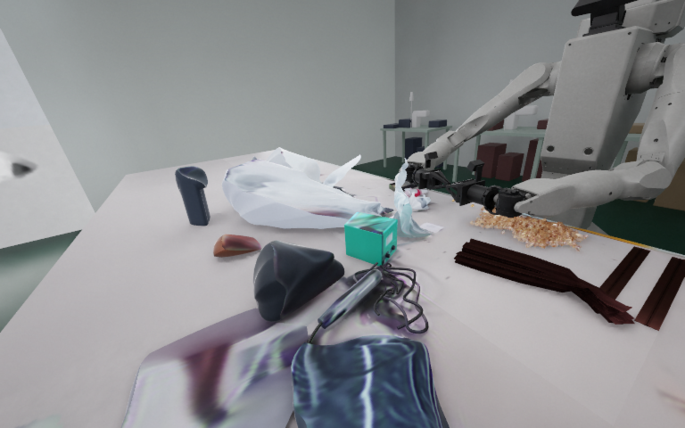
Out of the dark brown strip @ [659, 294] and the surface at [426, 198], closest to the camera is the dark brown strip @ [659, 294].
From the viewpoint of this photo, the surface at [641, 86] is 86 centimetres away.
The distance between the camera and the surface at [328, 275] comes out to 62 centimetres.
